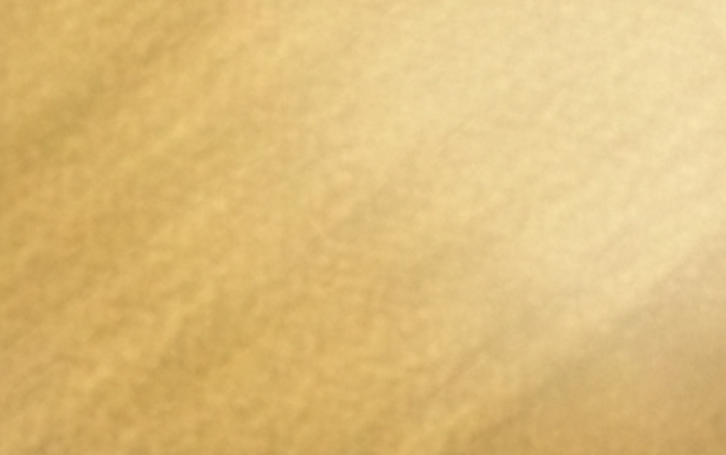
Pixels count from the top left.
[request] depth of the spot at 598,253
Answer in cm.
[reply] 18
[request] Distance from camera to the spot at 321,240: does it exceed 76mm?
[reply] yes
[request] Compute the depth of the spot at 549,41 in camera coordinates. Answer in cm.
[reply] 19
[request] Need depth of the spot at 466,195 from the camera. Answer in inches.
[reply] 7
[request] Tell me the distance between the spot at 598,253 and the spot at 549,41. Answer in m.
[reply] 0.02
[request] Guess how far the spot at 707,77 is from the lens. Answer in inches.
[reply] 7
